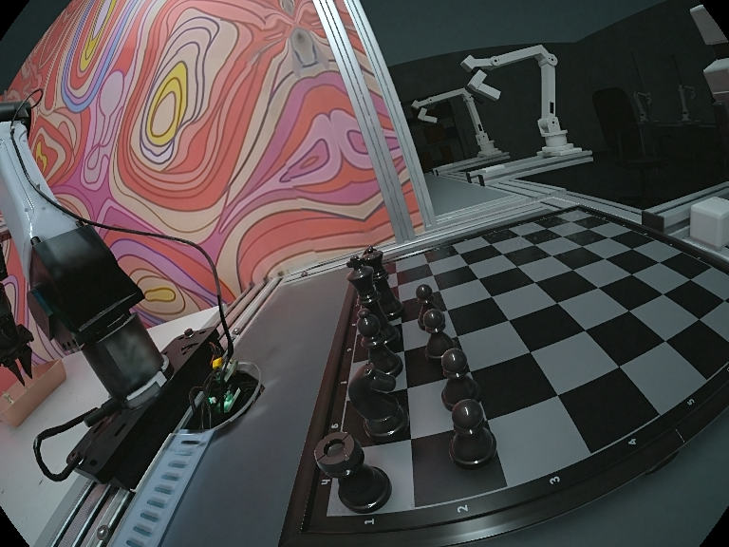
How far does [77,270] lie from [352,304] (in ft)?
0.760

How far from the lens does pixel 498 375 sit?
12.2cm

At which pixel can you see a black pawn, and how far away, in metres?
(466,451), 0.084 metres

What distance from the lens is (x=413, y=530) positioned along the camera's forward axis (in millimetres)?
68

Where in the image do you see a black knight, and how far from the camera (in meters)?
(363, 385), 0.107 meters

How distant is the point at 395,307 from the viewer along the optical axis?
203mm

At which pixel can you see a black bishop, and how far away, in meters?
(382, 363), 0.146 meters

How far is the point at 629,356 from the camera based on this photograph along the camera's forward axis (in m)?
0.092

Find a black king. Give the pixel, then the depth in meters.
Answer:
[366,299], 0.168 meters

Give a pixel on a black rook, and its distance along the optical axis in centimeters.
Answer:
[369, 497], 8.0 centimeters

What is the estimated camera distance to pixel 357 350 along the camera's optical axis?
183mm

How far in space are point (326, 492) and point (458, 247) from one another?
25.3 cm

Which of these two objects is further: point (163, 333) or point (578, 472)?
point (163, 333)

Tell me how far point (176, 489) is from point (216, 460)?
3.5cm

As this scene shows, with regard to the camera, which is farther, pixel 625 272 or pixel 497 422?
pixel 625 272

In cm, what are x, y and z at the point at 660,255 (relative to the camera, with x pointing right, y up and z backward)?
(21.5, 1.3, -14.0)

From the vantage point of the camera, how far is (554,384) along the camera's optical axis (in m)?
0.103

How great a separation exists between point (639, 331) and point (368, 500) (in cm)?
14.3

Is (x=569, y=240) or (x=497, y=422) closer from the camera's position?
(x=497, y=422)

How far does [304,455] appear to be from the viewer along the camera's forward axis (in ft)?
0.369

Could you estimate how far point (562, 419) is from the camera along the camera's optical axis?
86mm

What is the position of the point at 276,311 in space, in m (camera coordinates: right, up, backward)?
(-0.106, -0.046, -0.346)
